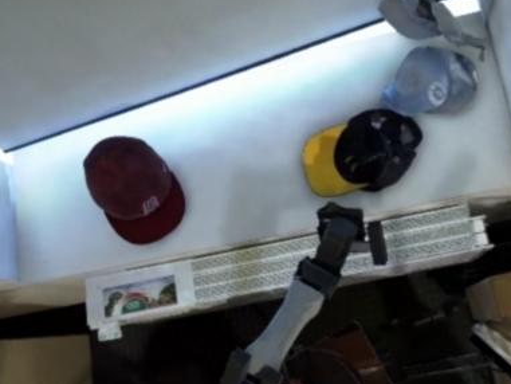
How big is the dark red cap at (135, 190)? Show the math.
Actual size ≈ 28.1 cm
Edges: (100, 140), (166, 234)
Size in pixels = √((166 - 100)² + (234 - 140)²) = 115 px
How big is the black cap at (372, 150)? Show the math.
Actual size ≈ 28.9 cm
Edges: (308, 180), (420, 129)
Size in pixels = √((420 - 308)² + (180 - 129)²) = 123 px
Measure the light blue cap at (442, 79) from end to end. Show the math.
Actual size ≈ 20.7 cm
Edges: (390, 82), (478, 77)
Size in pixels = √((478 - 390)² + (82 - 77)²) = 88 px
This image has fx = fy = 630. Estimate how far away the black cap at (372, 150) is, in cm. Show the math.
Distance from the camera = focal length × actual size / size in pixels = 630 × 28.9 / 123 = 148.0 cm
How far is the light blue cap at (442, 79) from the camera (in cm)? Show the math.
Distance from the camera = focal length × actual size / size in pixels = 630 × 20.7 / 88 = 148.2 cm
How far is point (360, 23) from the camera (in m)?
1.52
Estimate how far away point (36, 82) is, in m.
1.32
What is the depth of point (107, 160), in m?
1.37
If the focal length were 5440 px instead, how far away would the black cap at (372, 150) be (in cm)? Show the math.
Distance from the camera = focal length × actual size / size in pixels = 5440 × 28.9 / 123 = 1278.2 cm
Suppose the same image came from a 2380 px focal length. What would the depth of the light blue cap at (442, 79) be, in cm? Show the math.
Distance from the camera = focal length × actual size / size in pixels = 2380 × 20.7 / 88 = 559.8 cm
